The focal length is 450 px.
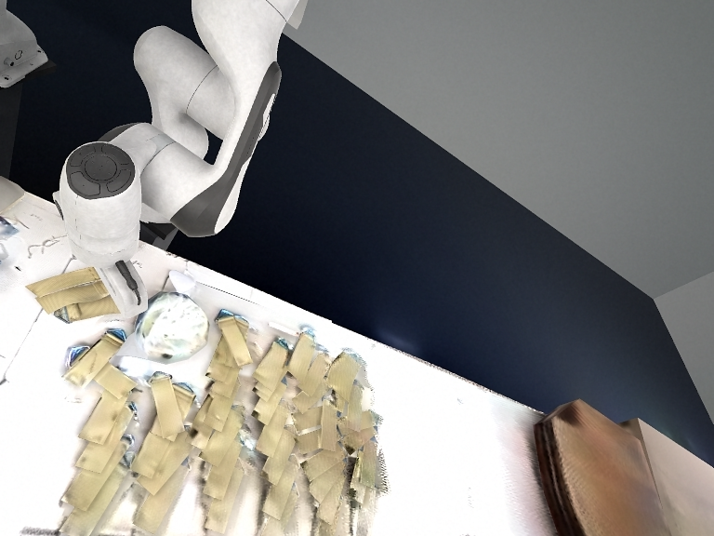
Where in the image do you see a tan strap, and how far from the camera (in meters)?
(315,413), 1.007 meters

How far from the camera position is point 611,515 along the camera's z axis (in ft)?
4.398

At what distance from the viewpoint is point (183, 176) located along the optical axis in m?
0.578

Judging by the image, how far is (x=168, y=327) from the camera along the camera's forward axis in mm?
854

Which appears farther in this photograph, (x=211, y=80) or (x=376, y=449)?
(x=376, y=449)

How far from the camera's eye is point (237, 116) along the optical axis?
0.569 meters

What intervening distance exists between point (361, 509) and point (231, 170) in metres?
0.762

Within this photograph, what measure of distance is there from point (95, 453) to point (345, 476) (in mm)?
492

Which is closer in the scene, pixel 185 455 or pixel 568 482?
pixel 185 455

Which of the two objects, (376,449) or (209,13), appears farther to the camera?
(376,449)

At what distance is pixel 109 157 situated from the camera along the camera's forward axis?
20.21 inches

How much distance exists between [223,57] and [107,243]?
0.909 ft

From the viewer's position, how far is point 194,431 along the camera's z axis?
0.828 m

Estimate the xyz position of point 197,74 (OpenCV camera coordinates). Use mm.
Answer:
(-273, -330, 763)

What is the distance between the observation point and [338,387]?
1.071 m

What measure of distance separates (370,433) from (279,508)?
0.949 ft

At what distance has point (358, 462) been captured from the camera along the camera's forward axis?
100.6cm

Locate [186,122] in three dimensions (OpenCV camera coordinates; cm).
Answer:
(-33.0, -28.1, 86.2)
